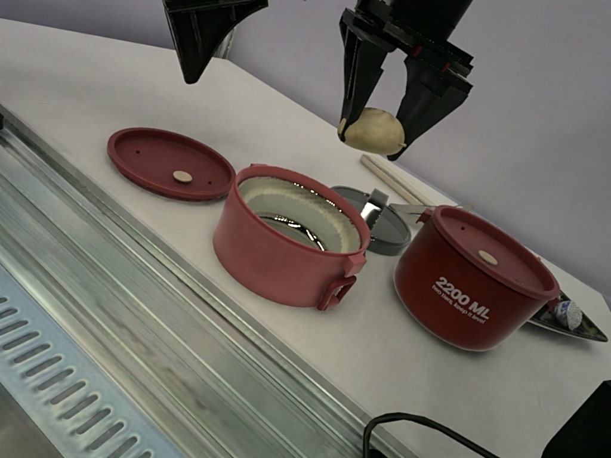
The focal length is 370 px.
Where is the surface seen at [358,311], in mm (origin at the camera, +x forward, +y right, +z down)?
(373, 54, 84)

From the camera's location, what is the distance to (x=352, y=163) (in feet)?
2.545

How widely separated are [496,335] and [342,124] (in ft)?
0.854

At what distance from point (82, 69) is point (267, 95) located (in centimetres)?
45.1

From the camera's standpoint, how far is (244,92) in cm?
86.1

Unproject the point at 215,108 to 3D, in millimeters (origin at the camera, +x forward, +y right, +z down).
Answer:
(680, -168, -225)

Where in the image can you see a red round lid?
(152, 152)

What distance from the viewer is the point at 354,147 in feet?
1.041

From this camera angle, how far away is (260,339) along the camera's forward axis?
31.0 centimetres

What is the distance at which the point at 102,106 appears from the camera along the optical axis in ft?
1.614

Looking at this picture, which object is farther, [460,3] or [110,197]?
[110,197]

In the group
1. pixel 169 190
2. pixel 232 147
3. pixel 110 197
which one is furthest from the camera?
pixel 232 147

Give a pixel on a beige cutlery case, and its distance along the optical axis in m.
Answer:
(379, 166), 0.764 m

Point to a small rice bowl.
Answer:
[567,315]

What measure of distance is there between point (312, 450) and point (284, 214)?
25.9 cm

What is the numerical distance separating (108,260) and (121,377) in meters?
0.102

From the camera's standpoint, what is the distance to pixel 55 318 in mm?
231

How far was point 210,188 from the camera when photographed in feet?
1.435

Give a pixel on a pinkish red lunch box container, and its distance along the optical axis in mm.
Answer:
(309, 247), 299 mm

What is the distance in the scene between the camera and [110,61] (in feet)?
2.107

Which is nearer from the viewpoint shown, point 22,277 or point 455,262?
point 22,277
